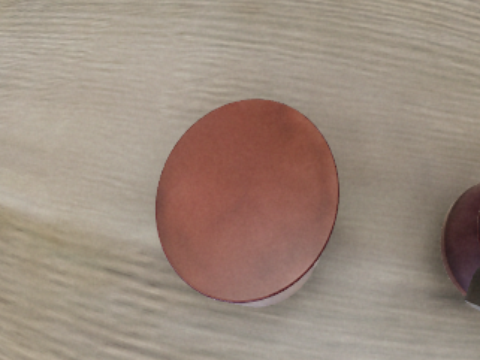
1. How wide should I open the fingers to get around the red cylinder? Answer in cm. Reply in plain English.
The red cylinder: about 3.6 cm.
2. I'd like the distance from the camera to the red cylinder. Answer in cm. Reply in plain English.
The camera is 7.5 cm from the red cylinder.
